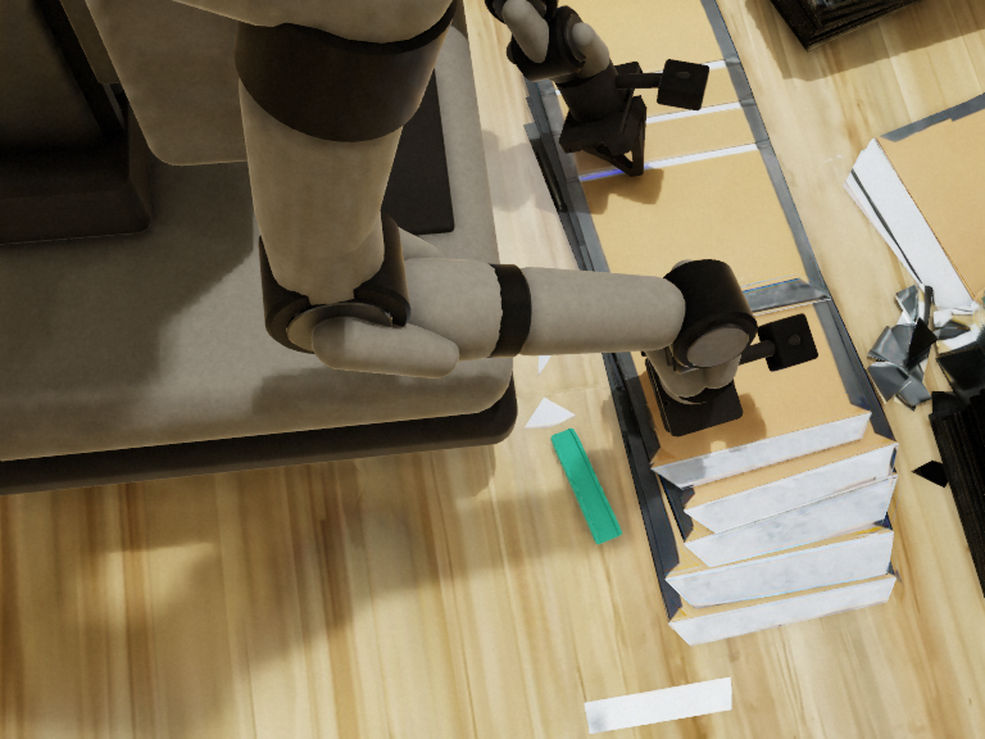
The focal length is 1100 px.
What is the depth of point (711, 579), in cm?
101.2
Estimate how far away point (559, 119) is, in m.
1.155
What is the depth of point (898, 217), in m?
1.154
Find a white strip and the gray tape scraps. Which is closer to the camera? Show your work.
White strip: at (720, 701), depth ≈ 97.9 cm
Gray tape scraps: at (907, 375), depth ≈ 108.8 cm
Compare the depths: 97.9 < 108.8
Answer: white strip
